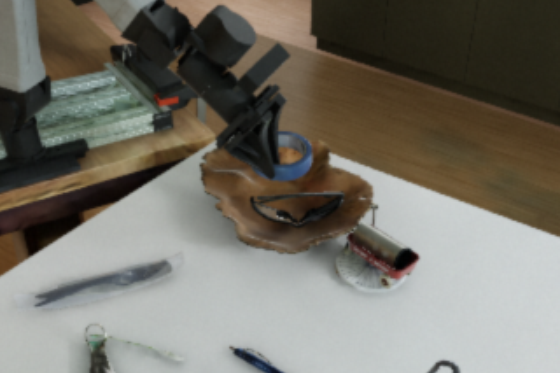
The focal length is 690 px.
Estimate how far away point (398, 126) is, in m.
2.845
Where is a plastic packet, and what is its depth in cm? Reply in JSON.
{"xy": [149, 270], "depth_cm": 95.0}
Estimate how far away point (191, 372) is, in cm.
82.5
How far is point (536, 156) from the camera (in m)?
2.679
